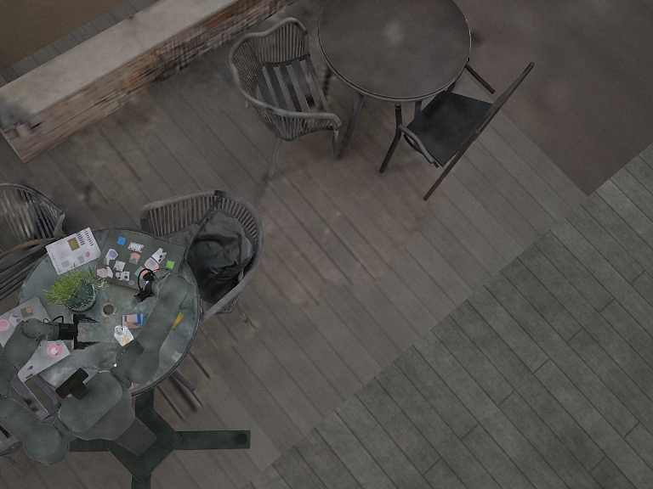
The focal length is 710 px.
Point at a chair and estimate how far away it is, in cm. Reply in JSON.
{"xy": [8, 244], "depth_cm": 341.2}
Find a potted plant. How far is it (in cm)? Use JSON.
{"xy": [74, 299], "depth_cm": 300.8}
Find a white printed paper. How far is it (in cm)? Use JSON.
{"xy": [79, 253], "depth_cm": 316.9}
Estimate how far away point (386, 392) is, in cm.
379.2
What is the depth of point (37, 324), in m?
2.70
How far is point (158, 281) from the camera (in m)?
2.78
